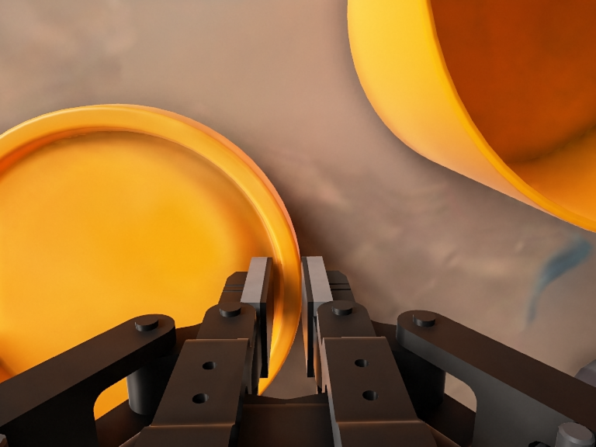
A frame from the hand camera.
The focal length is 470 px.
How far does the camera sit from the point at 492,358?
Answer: 9.3 centimeters
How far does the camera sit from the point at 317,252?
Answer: 18.5 centimeters
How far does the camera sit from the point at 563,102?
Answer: 16.8 centimeters
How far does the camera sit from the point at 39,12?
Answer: 15.9 centimeters
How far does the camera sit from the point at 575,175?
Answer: 14.4 centimeters
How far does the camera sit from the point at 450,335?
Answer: 10.1 centimeters
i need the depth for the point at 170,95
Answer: 16.8 centimeters
